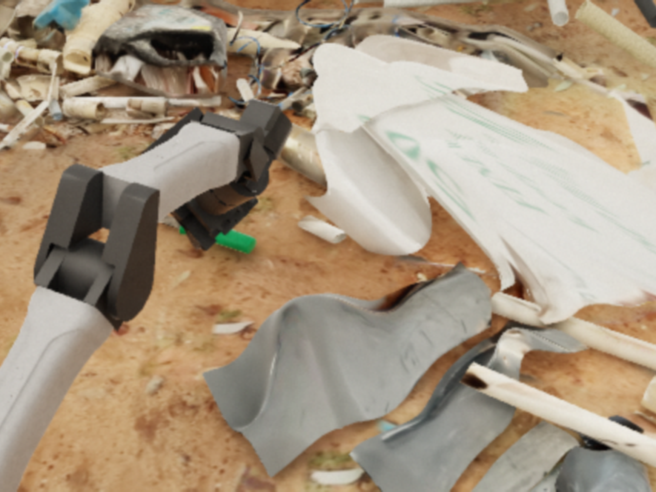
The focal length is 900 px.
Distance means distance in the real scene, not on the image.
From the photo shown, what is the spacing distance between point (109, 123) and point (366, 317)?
2.093ft

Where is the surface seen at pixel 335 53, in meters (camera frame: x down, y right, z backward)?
(-0.273, 0.011, -1.270)

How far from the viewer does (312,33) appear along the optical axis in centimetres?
168.4

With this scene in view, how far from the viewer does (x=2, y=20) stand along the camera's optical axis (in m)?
1.646

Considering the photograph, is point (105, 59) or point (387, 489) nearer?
point (387, 489)

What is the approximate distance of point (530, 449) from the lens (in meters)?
0.998

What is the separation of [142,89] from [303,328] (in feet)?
2.311

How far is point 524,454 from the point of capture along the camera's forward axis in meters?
0.992

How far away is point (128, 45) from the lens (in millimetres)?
1512

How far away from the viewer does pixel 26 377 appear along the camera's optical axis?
77.5cm

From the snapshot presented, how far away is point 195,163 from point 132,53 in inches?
26.38

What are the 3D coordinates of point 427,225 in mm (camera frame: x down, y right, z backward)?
(-30, 146, -1315)

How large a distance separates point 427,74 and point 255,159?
1.323ft

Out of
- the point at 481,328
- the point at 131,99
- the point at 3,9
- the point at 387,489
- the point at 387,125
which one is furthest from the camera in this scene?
the point at 3,9

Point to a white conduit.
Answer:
(593, 334)

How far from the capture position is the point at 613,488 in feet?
3.047

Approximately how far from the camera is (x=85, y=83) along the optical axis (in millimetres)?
1550

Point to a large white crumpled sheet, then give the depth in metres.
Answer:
(513, 205), 1.162 metres

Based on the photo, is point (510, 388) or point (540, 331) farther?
point (540, 331)
